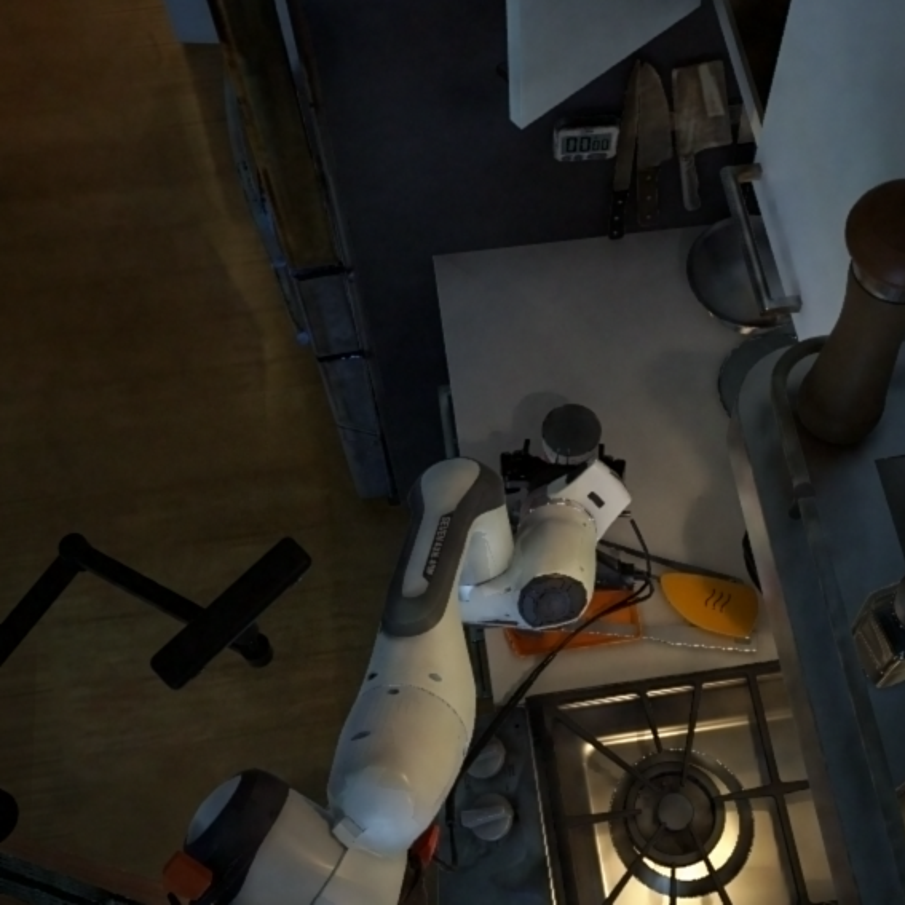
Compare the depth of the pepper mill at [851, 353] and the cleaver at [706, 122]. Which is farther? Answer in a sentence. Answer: The cleaver is more distant.
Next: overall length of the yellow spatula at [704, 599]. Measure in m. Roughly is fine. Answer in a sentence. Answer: It measures roughly 0.1 m.
